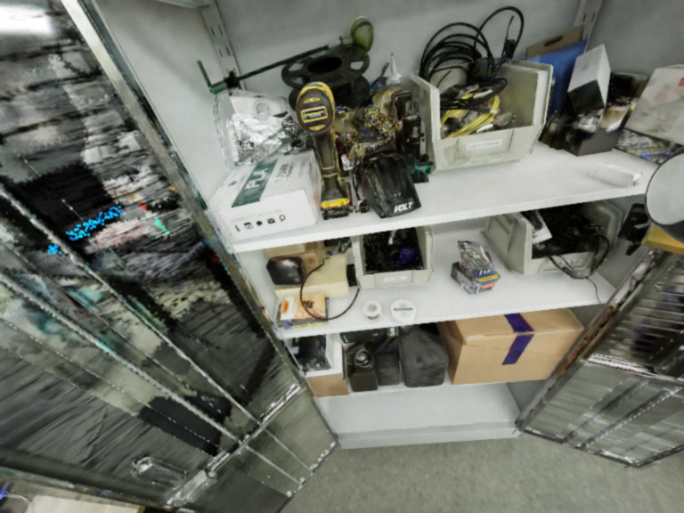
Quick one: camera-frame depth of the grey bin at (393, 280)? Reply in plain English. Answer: The scene depth at the grey bin at (393, 280) is 71.8 cm.
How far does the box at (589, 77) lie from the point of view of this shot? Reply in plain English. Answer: The camera's distance to the box at (589, 77) comes out to 50.5 cm.
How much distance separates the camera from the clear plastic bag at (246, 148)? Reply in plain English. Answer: The picture puts the clear plastic bag at (246, 148) at a depth of 57.4 cm.
